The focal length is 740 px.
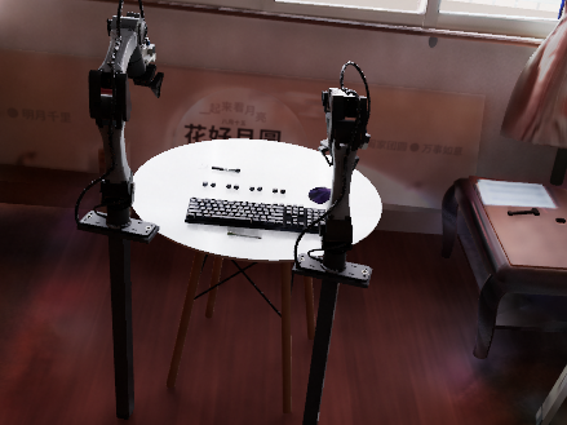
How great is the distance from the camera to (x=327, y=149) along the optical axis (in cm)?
228.2

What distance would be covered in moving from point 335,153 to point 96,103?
1.996ft

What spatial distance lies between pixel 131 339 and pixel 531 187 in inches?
75.49

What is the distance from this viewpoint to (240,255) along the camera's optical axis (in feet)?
6.758

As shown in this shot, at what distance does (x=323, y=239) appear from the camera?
1.953 meters

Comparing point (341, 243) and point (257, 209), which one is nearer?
point (341, 243)

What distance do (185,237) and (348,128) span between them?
57.7cm

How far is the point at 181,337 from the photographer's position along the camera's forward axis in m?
2.504

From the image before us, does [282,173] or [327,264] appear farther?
[282,173]

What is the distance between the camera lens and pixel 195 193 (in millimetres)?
2351

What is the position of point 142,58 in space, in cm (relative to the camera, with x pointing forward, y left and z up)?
(209.6, 39.1, 42.8)

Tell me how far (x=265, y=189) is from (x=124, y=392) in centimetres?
79.8

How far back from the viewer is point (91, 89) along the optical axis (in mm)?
1845

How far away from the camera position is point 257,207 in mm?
2246

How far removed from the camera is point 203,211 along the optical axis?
2204 mm

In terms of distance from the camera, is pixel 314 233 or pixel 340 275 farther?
pixel 314 233

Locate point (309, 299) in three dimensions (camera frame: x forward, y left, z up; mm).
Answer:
(2760, -97, -326)
